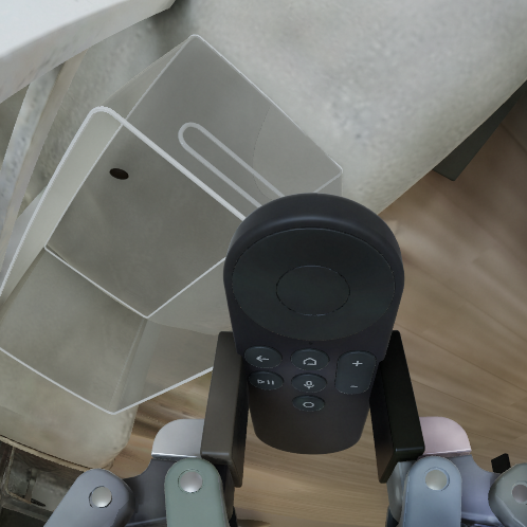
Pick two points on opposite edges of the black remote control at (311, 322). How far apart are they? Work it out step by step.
True span ≈ 3.9 cm
Endpoints: (226, 299), (388, 344)
Apparent span = sqrt((388 - 226)^2 + (344 - 299)^2) = 168 px
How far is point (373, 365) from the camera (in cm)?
10.1
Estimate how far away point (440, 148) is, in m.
0.30
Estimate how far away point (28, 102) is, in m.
0.17
